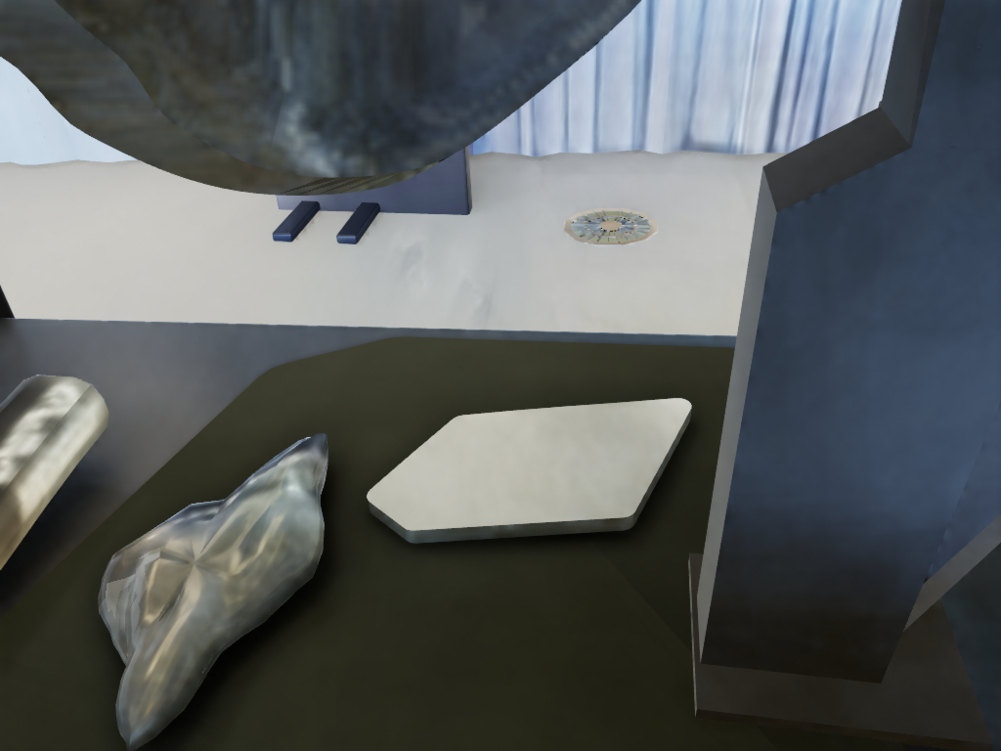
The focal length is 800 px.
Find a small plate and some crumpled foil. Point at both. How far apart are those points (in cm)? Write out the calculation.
Small plate: at (571, 477), depth: about 17.9 cm
Crumpled foil: at (153, 598), depth: about 14.5 cm
Gap in the image plane: about 8.0 cm
Depth gap = 17.9 - 14.5 = 3.4 cm
Total distance = sqrt(gap in the image plane^2 + depth gap^2) = sqrt(8.0^2 + 3.4^2) = 8.7 cm
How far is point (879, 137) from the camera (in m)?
0.09
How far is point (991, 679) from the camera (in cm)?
14.0
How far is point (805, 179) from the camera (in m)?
0.10
